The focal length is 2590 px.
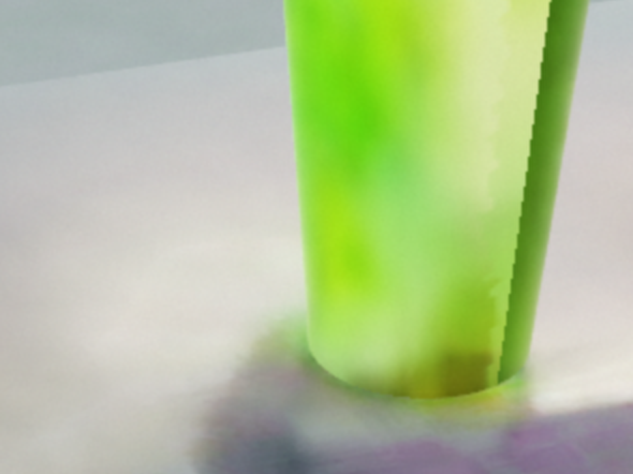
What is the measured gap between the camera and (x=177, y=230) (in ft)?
2.722

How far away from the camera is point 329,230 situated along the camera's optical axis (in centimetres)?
72.4

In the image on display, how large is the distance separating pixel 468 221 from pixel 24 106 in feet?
0.822

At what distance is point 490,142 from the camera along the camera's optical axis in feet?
2.285

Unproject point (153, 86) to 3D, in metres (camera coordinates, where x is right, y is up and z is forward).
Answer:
(-0.058, 0.053, 0.927)

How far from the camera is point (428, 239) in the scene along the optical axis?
71.0 cm

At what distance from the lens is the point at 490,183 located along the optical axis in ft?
2.309

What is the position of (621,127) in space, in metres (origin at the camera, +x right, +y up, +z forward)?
(0.107, 0.039, 0.907)

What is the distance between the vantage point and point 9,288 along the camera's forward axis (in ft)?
2.603

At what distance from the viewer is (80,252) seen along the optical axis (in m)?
0.815

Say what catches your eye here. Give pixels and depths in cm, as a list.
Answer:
- green container (458, 196): 70.3 cm

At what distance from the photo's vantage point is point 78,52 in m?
1.574
